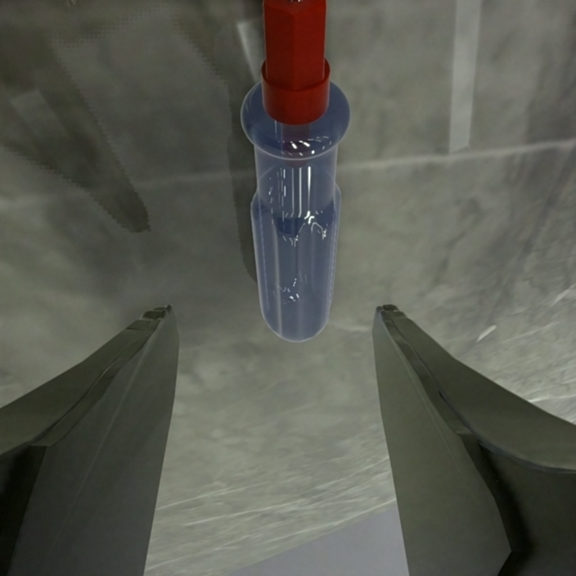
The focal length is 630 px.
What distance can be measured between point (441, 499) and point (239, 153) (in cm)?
8.2

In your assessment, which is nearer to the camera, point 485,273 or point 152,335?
point 152,335

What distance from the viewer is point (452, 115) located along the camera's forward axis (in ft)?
0.49

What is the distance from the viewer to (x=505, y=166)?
174mm

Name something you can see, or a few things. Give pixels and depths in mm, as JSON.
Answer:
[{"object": "blue screwdriver", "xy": [284, 137], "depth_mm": 113}]

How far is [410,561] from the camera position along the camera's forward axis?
120mm

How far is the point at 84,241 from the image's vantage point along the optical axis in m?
0.14

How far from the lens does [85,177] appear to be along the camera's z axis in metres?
0.13

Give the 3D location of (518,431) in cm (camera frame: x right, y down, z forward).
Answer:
(2.9, 1.8, 8.0)

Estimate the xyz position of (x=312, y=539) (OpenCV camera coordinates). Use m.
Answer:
(0.020, 0.206, 0.516)

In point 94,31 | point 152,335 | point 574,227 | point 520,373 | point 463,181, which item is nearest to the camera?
point 94,31

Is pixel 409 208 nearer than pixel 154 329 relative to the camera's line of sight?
No

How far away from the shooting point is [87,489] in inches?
3.66

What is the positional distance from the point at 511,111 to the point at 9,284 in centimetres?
12.8

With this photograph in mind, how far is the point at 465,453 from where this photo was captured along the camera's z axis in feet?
0.25

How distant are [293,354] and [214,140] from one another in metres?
0.11

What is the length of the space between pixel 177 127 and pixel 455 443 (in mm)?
82

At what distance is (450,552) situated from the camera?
0.09 m
